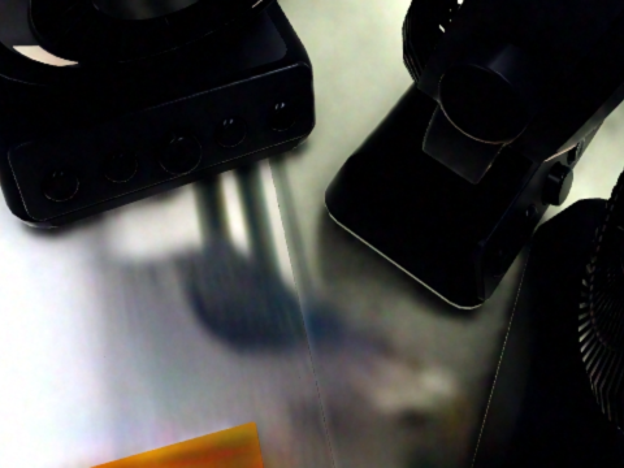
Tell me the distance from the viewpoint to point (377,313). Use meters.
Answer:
Looks like 0.487 m.
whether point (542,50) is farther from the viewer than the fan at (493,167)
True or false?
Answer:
false
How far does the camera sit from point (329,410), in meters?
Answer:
It's 0.454 m away.
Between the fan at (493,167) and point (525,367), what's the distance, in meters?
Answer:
About 0.117 m apart.
